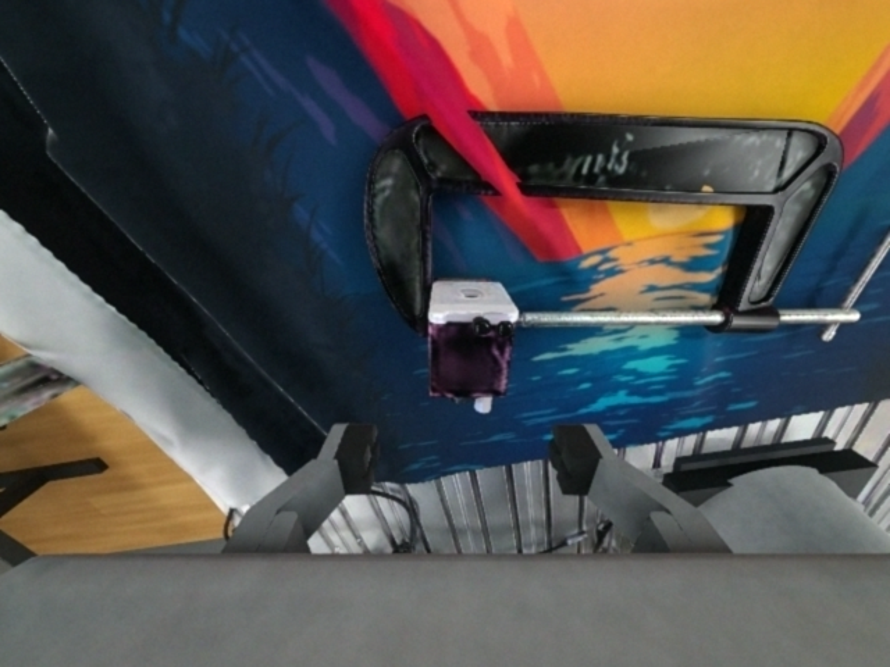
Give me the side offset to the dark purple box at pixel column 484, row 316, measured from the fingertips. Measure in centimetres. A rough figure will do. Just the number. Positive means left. -1
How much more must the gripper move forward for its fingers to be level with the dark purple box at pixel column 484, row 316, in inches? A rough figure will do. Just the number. 2
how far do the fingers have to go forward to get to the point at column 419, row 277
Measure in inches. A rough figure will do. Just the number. 4
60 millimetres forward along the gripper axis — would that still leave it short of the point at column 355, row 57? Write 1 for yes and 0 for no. 1
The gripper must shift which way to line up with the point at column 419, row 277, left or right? left
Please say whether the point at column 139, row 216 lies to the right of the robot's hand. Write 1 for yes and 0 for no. 0
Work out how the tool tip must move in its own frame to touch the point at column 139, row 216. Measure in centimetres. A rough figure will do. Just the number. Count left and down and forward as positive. 20, -7, 12
